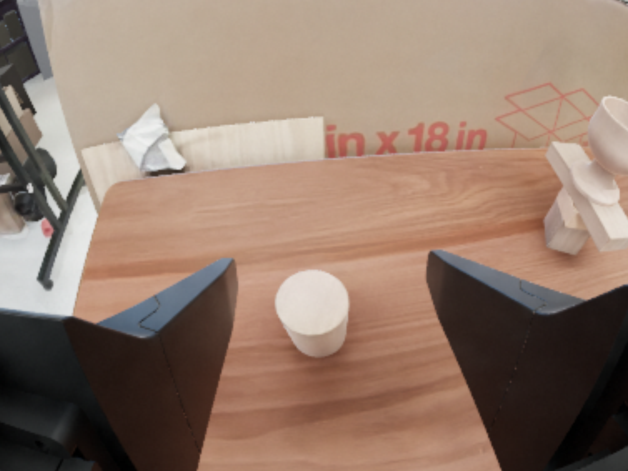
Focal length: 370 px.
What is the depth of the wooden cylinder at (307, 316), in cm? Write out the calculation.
Physical span ≈ 3.0 cm
Edges: (286, 329), (347, 294)
Span in pixels = sqrt((347 - 286)^2 + (329 - 294)^2) = 70 px
Distance = focal length * physical span / span in pixels = 370 * 3.0 / 70 = 15.9 cm
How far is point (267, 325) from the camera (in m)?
0.21
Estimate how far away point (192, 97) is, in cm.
27.6
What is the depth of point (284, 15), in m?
0.25
